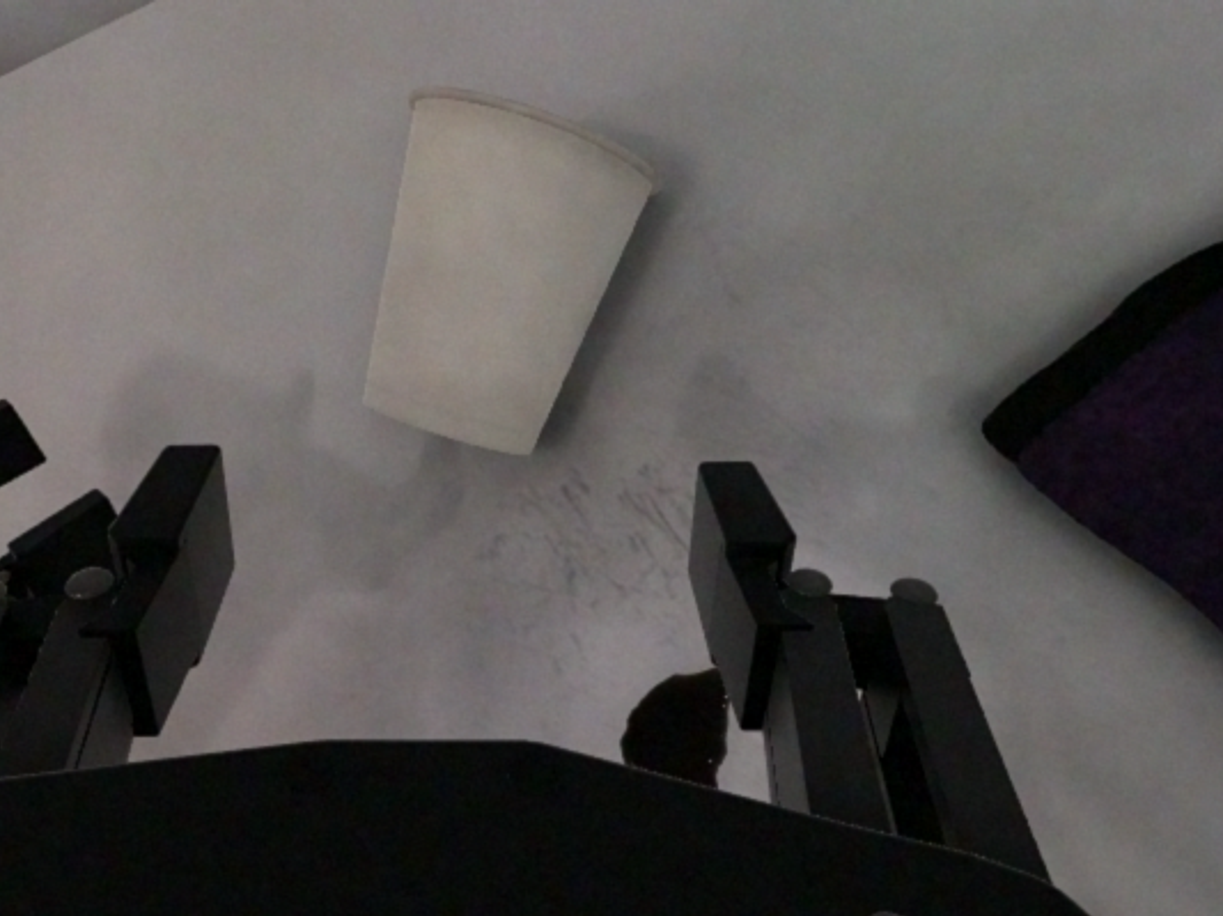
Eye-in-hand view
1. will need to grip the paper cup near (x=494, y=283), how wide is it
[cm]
roughly 5.7 cm
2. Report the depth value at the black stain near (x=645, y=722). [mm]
roughly 245 mm
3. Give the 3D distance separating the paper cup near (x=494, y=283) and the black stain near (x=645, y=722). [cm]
roughly 12.1 cm
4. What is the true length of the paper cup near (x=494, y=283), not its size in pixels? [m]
roughly 0.083 m
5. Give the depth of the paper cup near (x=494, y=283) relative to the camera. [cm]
roughly 23.2 cm
